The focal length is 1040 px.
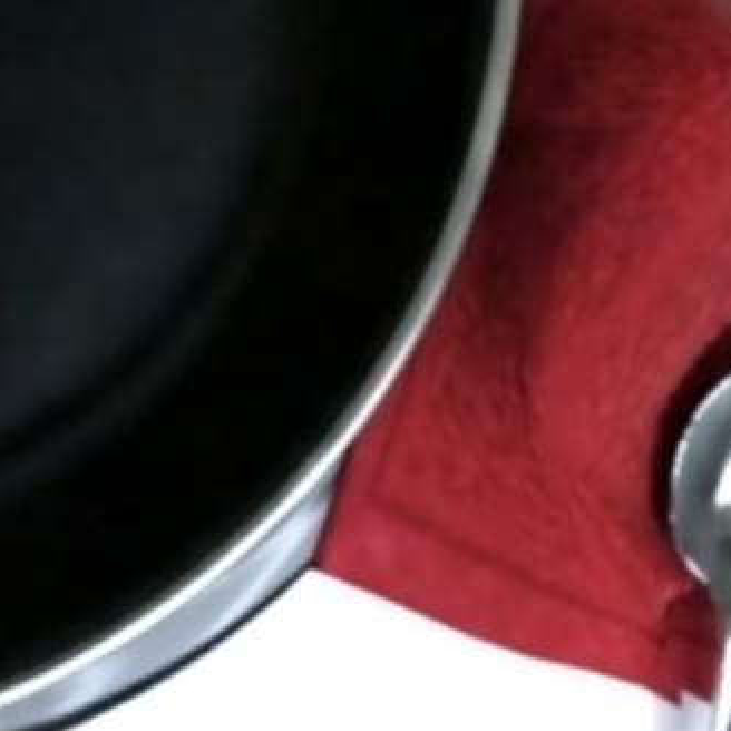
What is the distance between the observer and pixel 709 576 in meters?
0.208

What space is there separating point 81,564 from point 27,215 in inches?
2.08

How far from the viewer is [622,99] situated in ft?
0.490

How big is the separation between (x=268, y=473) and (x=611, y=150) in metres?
0.067

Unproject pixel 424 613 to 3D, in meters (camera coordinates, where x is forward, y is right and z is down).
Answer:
(0.198, 0.010, 0.046)

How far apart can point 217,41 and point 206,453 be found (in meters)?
0.063

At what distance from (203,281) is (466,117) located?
5.0cm

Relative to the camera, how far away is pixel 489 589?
198 mm

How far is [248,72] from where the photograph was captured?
160 mm

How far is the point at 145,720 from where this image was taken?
19.1 cm

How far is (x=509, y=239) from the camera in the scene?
16.8 centimetres

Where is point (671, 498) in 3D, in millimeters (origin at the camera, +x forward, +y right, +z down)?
(198, 55, 24)

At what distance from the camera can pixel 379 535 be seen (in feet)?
0.625

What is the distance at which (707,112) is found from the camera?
15.0 cm

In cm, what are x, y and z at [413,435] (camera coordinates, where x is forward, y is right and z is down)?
(18.6, 0.8, 1.2)

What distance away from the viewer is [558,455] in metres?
0.183

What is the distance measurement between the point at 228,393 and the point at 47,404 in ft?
0.098
